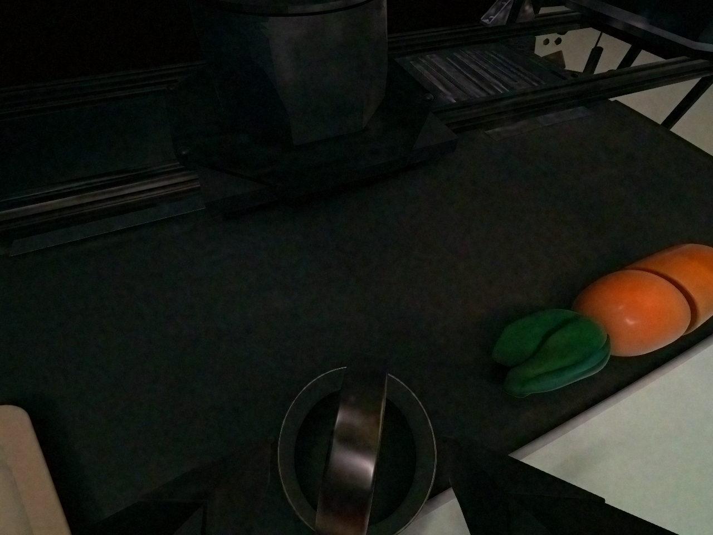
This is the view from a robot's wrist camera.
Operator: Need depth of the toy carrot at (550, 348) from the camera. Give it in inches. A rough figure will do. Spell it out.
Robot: Five inches.
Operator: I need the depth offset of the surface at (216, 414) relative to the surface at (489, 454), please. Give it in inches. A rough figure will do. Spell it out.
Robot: Three inches.
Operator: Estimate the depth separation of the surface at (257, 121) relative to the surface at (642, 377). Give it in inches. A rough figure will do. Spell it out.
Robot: Two inches.
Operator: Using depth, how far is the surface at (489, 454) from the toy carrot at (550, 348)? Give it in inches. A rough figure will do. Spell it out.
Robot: Three inches.
